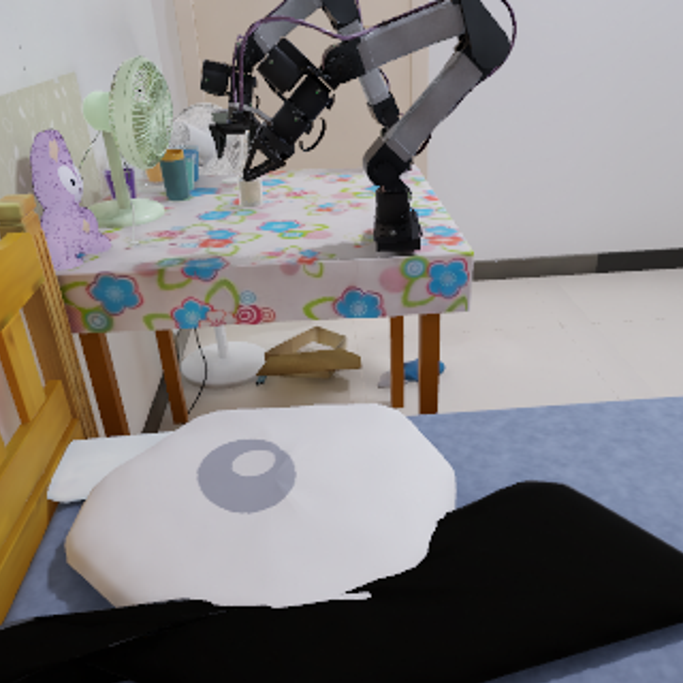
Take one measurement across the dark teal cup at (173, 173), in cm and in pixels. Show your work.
True size ≈ 11.6 cm
Opposite edges: (170, 149), (178, 200)
Apparent size = √((178 - 170)² + (200 - 149)²) = 52 px
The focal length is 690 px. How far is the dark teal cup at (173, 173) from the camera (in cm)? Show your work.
Distance from the camera = focal length · true size / apparent size = 690 · 11.6 / 52 = 153.9 cm
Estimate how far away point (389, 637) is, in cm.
81.5
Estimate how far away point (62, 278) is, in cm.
125.8
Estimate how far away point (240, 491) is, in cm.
102.0
